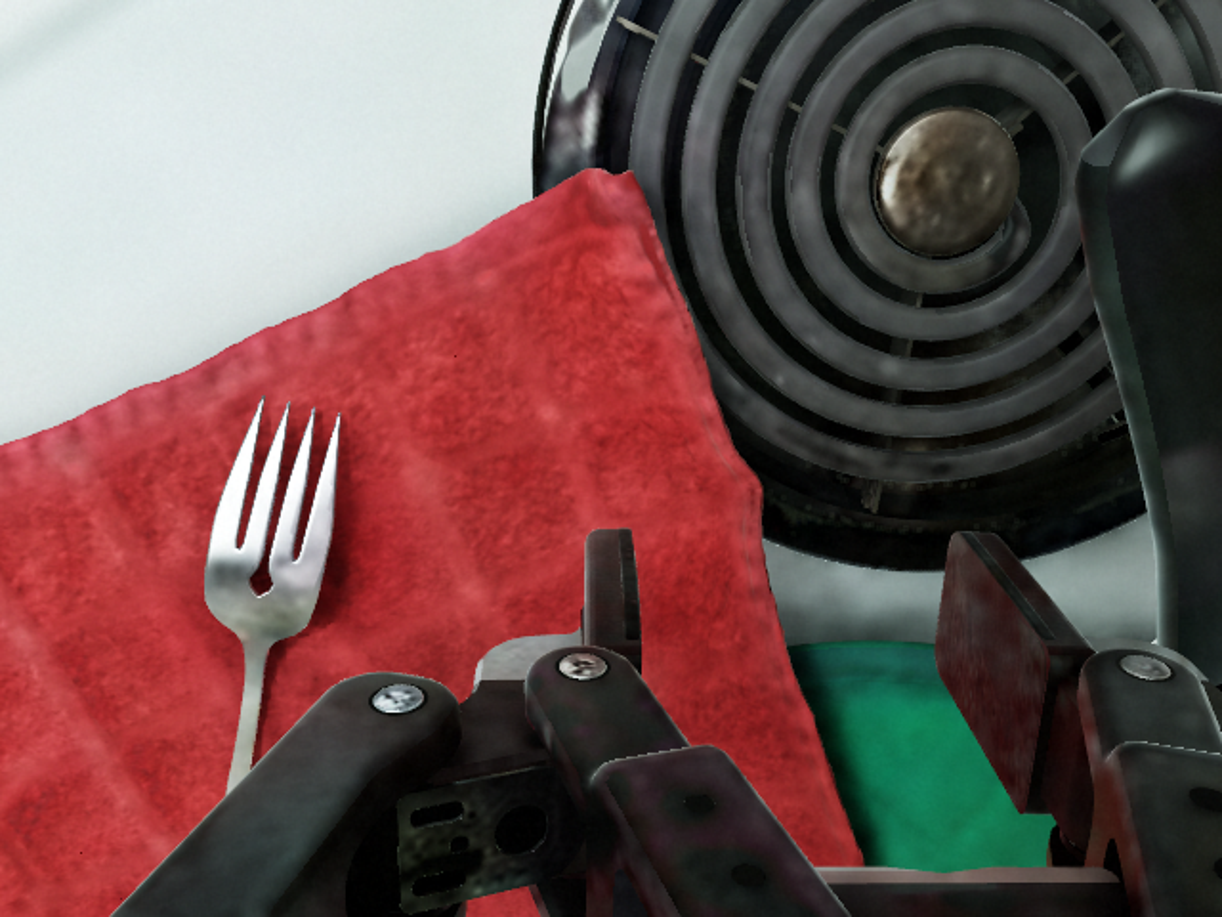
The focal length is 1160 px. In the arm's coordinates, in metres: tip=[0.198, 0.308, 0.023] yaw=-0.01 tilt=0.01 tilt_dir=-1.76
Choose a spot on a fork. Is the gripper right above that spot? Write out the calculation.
Fork: at (281, 602)
Where the gripper would land: (717, 412)
Offset right in the picture ~ -0.098 m
Offset up in the picture ~ -0.048 m
Picture right, in the arm's axes = (cos(yaw), sin(yaw)) = (cos(-0.01), sin(-0.01)) = (1.000, -0.010)
Picture up, in the arm's axes = (-sin(yaw), cos(yaw)) = (0.010, 1.000)
Move = offset right * picture right + offset up * picture up = -0.098 * (1.000, -0.010) + (-0.048) * (0.010, 1.000) = (-0.098, -0.047) m
Target = tip + move = (0.198, 0.308) + (-0.098, -0.047) = (0.100, 0.261) m
Length of the move = sqrt((-0.098)**2 + (-0.047)**2) = 0.109 m
Lined up (within 0.02 m)? 0.109 >= 0.02, so no
